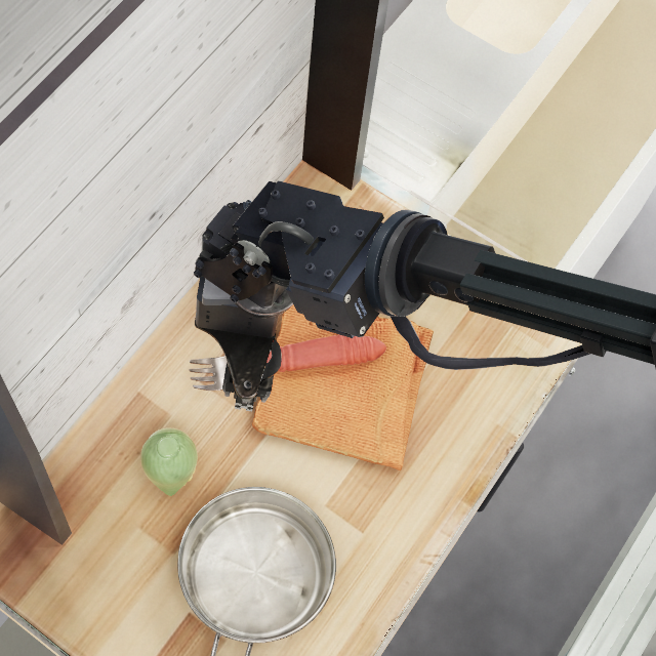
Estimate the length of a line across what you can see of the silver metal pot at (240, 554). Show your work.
Physical span ≈ 9.6 cm
Opposite edges: (184, 597), (328, 533)
Span in pixels = sqrt((328 - 184)^2 + (597 - 533)^2) = 158 px
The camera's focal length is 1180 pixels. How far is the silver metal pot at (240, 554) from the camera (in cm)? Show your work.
Depth = focal length * physical span / span in pixels = 1180 * 9.6 / 158 = 71.7 cm
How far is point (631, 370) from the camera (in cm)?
136.2
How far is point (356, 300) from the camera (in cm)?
51.2
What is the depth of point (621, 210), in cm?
105.1
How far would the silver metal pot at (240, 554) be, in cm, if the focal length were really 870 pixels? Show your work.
Depth = focal length * physical span / span in pixels = 870 * 9.6 / 158 = 52.9 cm
